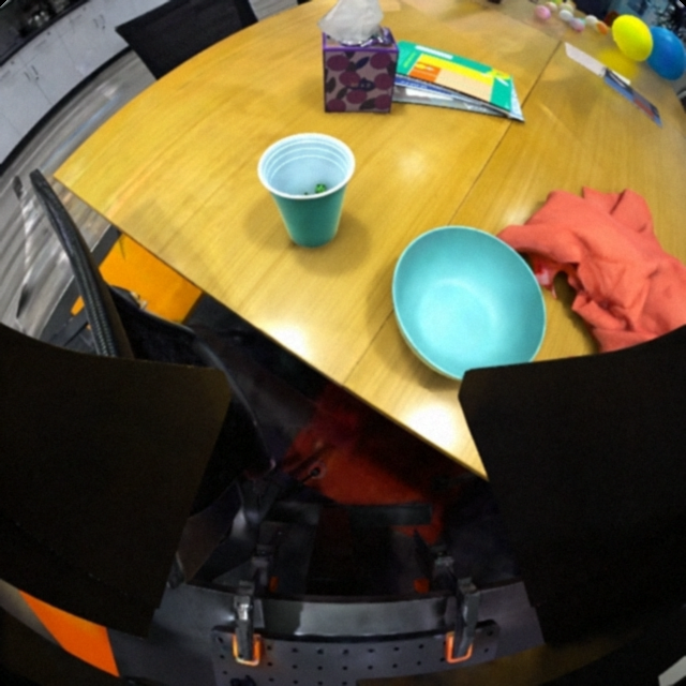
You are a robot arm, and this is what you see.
Prompt: Is the gap between the fingertips and the teal cup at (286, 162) smaller than 0.5 m?
a) Yes
b) No
Response: a

Prompt: Is the gap between the fingertips and the teal bowl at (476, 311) smaller than 0.7 m?
a) Yes
b) No
Response: a

Prompt: Is the gap between the fingertips and the point at (586, 277) smaller than 0.7 m?
a) Yes
b) No
Response: a

Prompt: Is the gap between the fingertips and the point at (314, 257) smaller than 0.77 m?
a) No
b) Yes
Response: b

